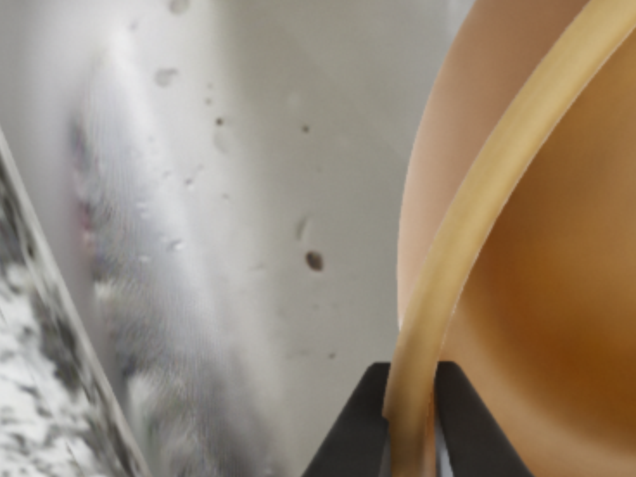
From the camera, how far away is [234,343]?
1.230 feet

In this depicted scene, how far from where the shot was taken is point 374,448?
3.40 inches

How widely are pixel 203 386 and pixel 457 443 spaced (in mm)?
288

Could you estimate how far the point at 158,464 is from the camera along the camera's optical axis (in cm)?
30.0

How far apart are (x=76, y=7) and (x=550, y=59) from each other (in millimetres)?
241

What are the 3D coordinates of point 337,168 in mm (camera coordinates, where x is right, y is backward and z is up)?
(9, -344, 29)

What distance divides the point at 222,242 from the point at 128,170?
57 millimetres

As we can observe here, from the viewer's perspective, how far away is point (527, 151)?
76 millimetres

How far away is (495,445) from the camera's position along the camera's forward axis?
85mm

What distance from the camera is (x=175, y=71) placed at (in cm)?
31.3

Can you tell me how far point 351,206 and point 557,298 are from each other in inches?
7.50

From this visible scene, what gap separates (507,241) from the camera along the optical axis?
161 millimetres

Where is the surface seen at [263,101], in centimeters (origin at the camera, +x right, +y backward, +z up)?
(-2.1, -32.4, 5.4)

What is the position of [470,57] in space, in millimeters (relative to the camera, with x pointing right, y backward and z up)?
(20, -107, 24)

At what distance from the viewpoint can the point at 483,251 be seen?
16.1 centimetres

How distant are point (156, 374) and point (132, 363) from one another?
0.083 feet

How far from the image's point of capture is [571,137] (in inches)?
5.89

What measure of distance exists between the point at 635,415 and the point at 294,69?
0.618ft
